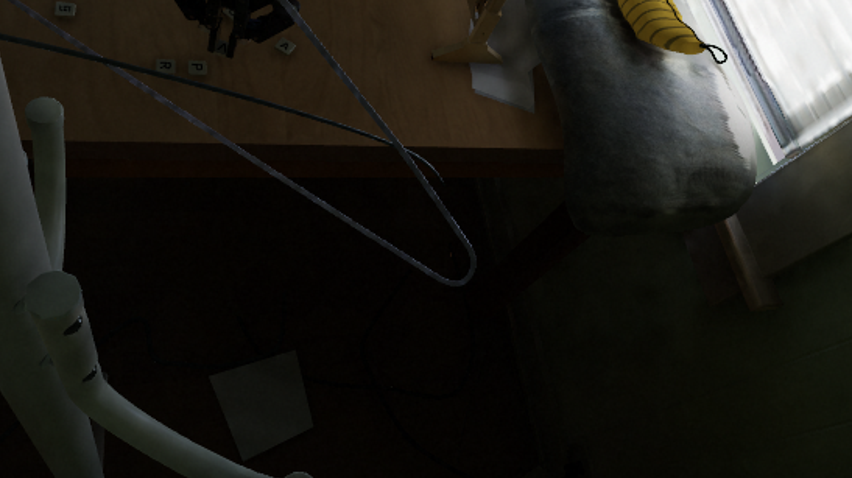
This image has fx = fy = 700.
What's the actual width across the sheet at pixel <246, 391>?
Answer: Around 0.148 m across.
the sheet at pixel <246, 391> vs the white coat stand at pixel <11, 260>, which is further away
Answer: Probably the sheet.
How far is the yellow banana pouch at pixel <656, 0> from me, looking through this camera?
Answer: Roughly 0.859 m.
